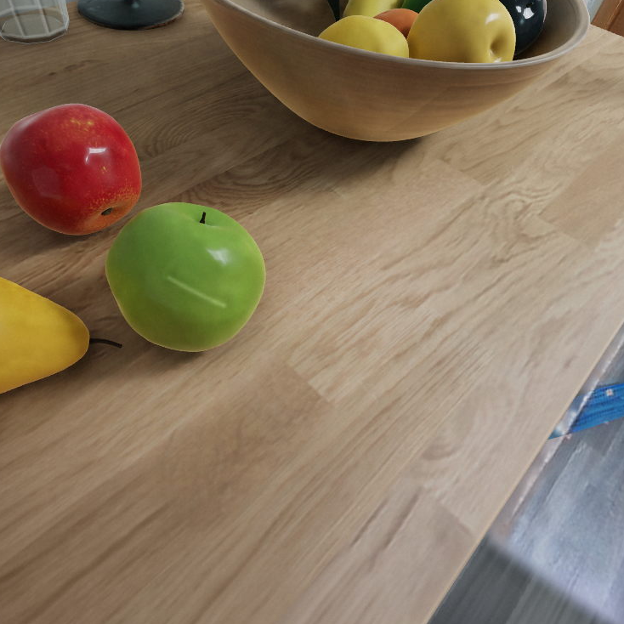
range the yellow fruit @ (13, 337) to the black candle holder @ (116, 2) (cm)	49
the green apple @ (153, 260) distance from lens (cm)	21
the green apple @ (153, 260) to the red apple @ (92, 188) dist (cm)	10
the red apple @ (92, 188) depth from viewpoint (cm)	27
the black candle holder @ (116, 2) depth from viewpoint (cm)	53
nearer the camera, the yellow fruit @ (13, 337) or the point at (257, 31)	yellow fruit @ (13, 337)
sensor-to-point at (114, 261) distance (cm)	22
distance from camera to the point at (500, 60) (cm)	33
